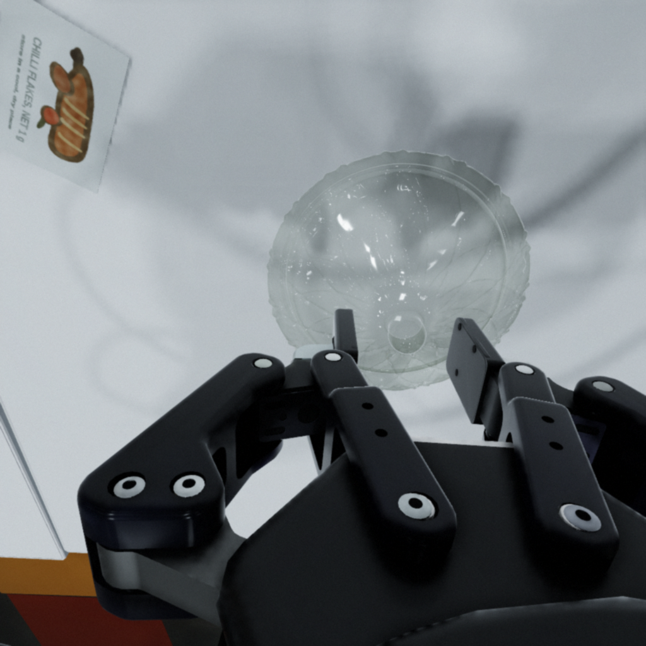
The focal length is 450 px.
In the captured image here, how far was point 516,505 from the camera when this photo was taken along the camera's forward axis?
3.14 inches

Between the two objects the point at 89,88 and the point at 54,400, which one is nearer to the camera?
the point at 89,88

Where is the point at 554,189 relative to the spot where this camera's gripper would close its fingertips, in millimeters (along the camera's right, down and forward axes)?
(72, -63, 28)

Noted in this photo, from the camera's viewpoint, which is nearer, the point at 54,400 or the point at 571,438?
the point at 571,438

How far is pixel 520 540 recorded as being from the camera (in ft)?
0.24

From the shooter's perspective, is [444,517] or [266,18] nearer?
[444,517]

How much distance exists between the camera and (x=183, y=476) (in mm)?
79

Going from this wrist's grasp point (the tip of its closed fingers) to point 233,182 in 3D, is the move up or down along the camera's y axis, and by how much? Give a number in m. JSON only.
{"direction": "up", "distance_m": 0.068}

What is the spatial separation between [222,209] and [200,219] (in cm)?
1.2

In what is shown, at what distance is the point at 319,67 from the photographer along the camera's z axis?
0.581ft

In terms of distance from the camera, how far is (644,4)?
0.535ft

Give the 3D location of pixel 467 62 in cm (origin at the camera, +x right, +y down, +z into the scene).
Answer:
(5.6, -10.1, 17.4)

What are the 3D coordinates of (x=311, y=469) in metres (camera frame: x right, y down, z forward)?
(-0.007, 0.095, 0.291)

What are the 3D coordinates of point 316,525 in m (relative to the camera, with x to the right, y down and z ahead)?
(-0.001, 0.033, 0.073)

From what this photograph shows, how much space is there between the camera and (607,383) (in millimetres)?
118

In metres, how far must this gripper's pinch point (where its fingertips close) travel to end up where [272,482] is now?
0.18

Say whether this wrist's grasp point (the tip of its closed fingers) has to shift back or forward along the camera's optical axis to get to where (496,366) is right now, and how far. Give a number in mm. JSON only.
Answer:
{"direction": "back", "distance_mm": 39}

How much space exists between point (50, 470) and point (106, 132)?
0.754 feet

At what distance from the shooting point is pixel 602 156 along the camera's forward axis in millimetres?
190

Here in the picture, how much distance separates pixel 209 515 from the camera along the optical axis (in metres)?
0.07

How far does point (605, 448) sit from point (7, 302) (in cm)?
27.1

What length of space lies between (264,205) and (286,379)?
0.363 ft

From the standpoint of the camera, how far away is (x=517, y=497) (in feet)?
0.27

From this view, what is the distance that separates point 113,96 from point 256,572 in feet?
0.62

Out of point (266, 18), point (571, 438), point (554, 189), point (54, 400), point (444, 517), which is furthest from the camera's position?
point (54, 400)

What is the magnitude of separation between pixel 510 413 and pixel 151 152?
177 mm

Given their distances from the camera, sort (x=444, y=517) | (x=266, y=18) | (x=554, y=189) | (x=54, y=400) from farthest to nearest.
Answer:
(x=54, y=400)
(x=554, y=189)
(x=266, y=18)
(x=444, y=517)
